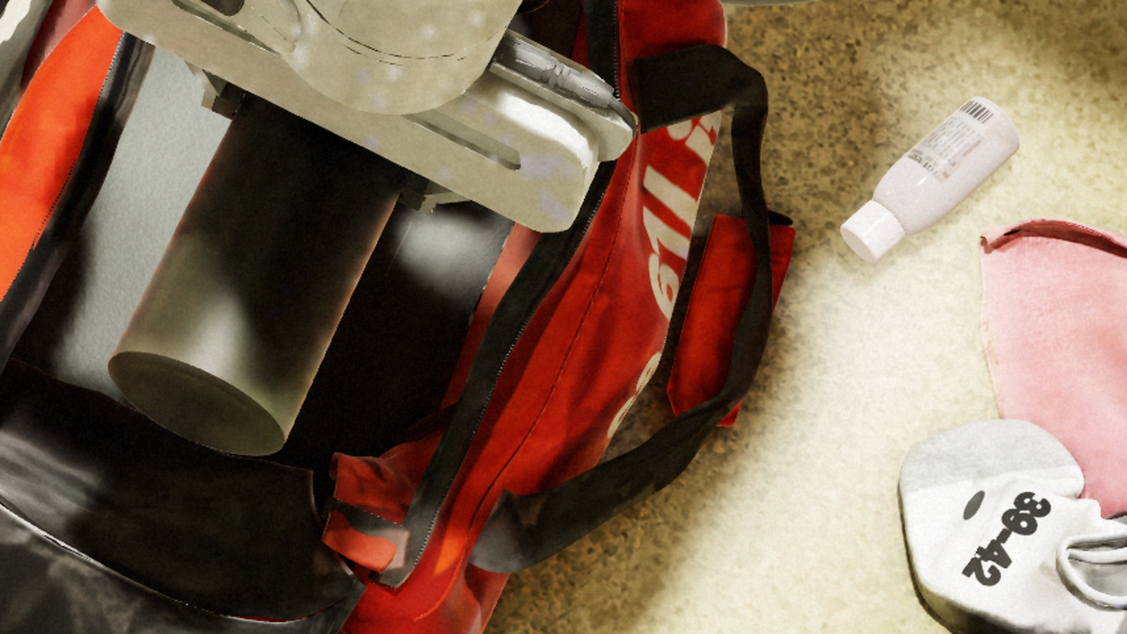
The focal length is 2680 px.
**Question:** Tell me how far into the scene the small white bottle at column 922, row 203 sits, measured from the camera. [mm]
**Answer:** 1273 millimeters

**Question:** Grasp planning: width of the small white bottle at column 922, row 203 in mm?
**Answer:** 35 millimeters

**Question:** Depth to the black tumbler bottle at column 276, row 292, please. [mm]
**Answer:** 1018 millimeters

